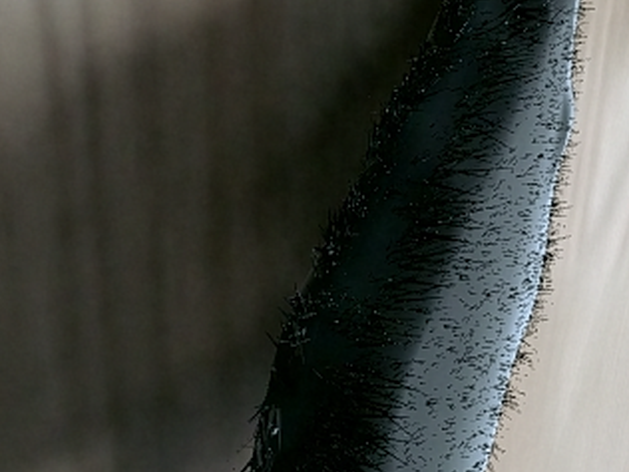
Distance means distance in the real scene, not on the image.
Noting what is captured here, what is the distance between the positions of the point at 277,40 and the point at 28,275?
0.109 ft

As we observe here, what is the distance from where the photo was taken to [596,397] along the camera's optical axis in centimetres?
25.3

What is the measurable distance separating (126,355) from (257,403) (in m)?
0.027

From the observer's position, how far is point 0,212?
4.13 inches

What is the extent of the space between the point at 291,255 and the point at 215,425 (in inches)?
0.81

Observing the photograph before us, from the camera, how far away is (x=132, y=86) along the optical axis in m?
0.111

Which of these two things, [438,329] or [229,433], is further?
[229,433]

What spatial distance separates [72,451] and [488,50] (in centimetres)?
5.4

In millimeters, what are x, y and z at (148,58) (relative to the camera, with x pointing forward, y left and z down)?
(111, 14, -15)

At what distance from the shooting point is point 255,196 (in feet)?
0.433

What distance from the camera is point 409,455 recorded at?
10.1cm

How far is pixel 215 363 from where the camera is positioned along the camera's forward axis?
139 millimetres

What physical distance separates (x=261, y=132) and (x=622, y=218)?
0.112 meters

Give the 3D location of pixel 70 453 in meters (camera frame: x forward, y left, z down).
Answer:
(0.125, 0.023, 0.021)

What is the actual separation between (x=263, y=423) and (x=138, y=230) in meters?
0.041

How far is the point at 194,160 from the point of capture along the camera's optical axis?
12.2 centimetres

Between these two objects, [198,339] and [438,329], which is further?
[198,339]

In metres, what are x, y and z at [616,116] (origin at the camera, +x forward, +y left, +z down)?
(0.202, -0.047, -0.019)

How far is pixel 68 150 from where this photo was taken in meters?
0.108

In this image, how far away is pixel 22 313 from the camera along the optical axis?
11.2 centimetres
